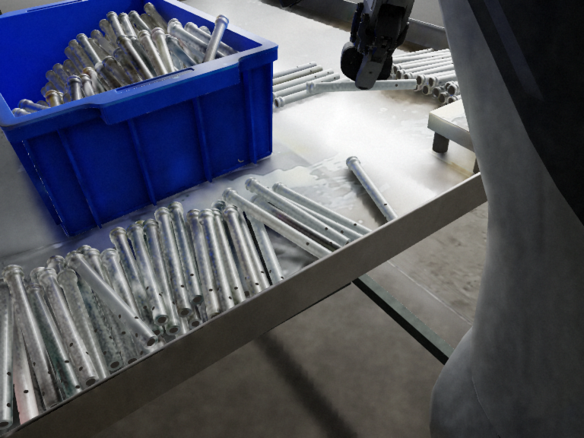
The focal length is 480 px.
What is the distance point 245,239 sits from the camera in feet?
1.41

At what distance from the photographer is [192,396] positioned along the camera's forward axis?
1.30 metres

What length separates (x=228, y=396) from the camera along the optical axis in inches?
51.13

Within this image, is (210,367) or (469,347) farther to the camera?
(210,367)

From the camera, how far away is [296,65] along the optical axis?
0.80m

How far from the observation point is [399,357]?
1368 millimetres

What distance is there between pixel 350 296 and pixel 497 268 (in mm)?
1355

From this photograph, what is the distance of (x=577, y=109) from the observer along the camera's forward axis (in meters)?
0.13

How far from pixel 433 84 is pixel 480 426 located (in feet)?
1.65

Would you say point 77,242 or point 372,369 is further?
point 372,369

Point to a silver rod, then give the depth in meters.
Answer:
(310,87), 0.553 meters

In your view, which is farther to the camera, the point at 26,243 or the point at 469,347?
the point at 26,243

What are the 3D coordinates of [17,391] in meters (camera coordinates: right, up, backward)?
(-0.189, -0.118, -0.328)

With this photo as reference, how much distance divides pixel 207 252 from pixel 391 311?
0.85 m

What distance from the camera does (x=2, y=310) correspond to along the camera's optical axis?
1.208ft

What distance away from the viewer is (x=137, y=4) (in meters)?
0.72

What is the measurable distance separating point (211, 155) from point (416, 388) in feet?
3.34

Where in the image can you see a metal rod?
[166, 59]

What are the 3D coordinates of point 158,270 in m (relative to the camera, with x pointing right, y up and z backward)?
(-0.110, -0.042, -0.395)
